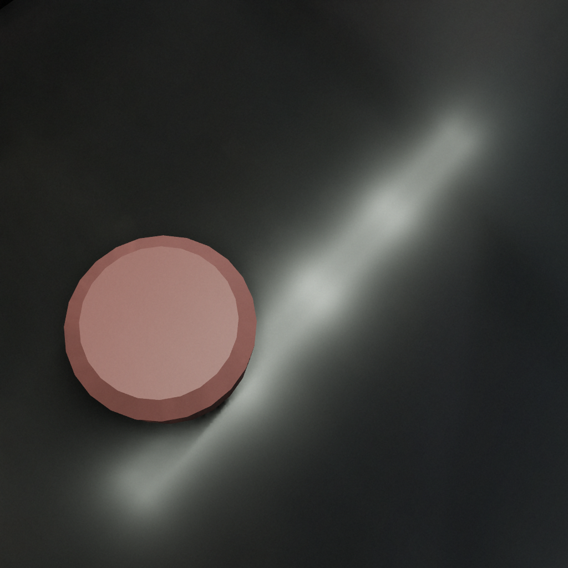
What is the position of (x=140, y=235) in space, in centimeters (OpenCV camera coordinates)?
(-4.8, -1.6, 18.1)

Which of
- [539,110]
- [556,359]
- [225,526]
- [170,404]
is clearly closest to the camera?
[170,404]

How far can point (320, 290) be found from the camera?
0.598ft

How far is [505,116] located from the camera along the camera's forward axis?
20.9 centimetres

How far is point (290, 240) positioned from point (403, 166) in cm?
5.2

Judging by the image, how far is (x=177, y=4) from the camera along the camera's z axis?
0.21m

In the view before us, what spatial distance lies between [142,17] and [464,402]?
0.18 m

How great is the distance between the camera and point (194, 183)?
18.8cm

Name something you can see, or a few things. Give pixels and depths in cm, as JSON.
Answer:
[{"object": "small pink cylinder", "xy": [140, 303], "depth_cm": 13.9}]

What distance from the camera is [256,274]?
18.1cm

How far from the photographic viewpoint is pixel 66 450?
0.16m

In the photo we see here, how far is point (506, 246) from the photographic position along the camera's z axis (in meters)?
0.19

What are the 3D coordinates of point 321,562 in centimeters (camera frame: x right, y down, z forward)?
(1.1, 8.2, 16.0)

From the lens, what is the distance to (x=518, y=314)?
0.19 meters

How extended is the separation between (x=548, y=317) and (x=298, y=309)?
88 millimetres

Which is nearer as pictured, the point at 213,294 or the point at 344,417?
the point at 213,294

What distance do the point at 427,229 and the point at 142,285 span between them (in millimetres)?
104

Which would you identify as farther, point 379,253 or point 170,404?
point 379,253
